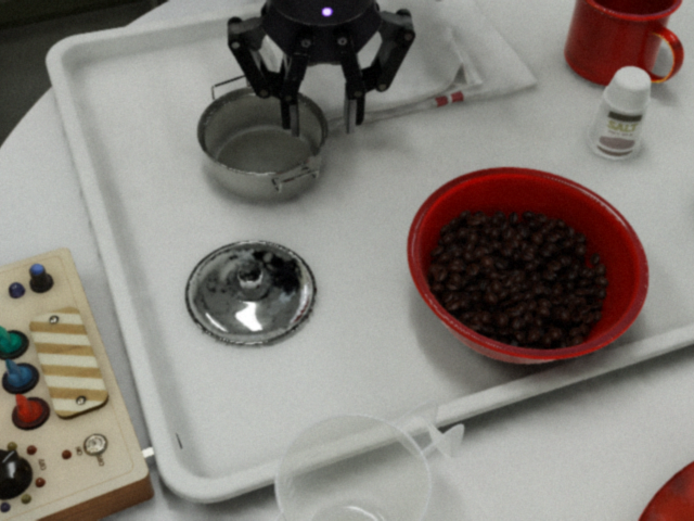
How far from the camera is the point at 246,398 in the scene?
626mm

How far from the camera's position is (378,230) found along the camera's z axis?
72.0 cm

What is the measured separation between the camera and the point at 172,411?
61.2 cm

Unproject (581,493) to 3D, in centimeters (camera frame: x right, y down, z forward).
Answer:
(14.7, 14.6, 59.1)

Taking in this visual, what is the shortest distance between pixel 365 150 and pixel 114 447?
1.065 ft

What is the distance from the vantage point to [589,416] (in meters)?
0.627

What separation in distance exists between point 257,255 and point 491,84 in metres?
0.277

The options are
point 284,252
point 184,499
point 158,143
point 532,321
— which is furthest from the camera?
point 158,143

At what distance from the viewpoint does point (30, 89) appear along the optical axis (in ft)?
6.320

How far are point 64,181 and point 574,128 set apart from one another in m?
0.419

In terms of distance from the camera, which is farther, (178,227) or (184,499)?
(178,227)

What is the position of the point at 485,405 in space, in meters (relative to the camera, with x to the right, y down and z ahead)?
(0.088, 0.092, 0.599)

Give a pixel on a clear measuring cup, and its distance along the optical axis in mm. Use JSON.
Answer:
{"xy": [375, 477], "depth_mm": 565}

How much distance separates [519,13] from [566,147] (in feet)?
0.600

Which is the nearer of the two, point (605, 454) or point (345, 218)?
point (605, 454)

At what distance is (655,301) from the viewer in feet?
2.248

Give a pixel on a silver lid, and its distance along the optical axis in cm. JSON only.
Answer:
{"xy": [256, 286], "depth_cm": 66.6}

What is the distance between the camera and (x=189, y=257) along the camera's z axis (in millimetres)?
699

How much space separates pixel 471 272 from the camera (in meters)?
0.659
